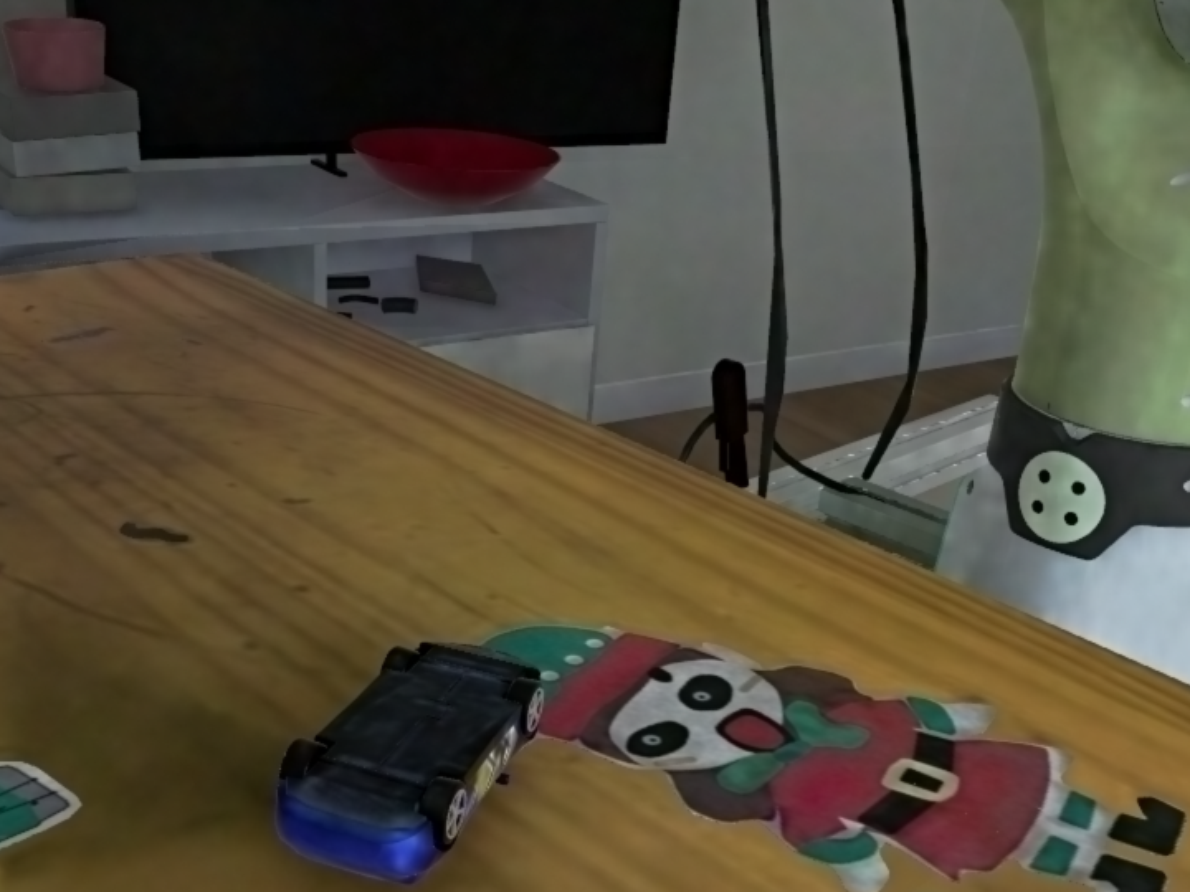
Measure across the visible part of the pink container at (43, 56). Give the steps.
Actual size ≈ 12.5 cm
Edge pixels: (8, 54), (103, 54)
Size in the image = 103 - 8 = 95 px
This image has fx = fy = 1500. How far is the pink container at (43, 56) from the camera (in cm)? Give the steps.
Depth = focal length * actual size / size in the image = 1500 * 12.5 / 95 = 197.4 cm
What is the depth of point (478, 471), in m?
0.464
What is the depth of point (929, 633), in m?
0.391
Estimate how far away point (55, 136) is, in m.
2.075
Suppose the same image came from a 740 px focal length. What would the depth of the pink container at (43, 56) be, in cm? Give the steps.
Depth = focal length * actual size / size in the image = 740 * 12.5 / 95 = 97.4 cm
